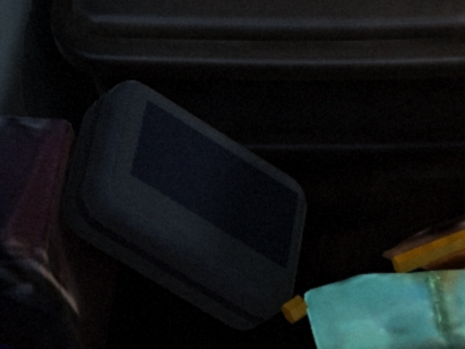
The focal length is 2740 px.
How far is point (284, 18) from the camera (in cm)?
160.0
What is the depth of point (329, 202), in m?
1.572
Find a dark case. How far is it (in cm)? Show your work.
Position in the image: (137, 166)
Endpoints: (78, 140), (296, 271)
Size in the image = sqrt((296 - 78)**2 + (271 - 140)**2) = 254 px
True size ~ 14.0 cm
Distance from the camera = focal length * true size / size in the image = 2740 * 14.0 / 254 = 151.0 cm
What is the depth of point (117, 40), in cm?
162.5
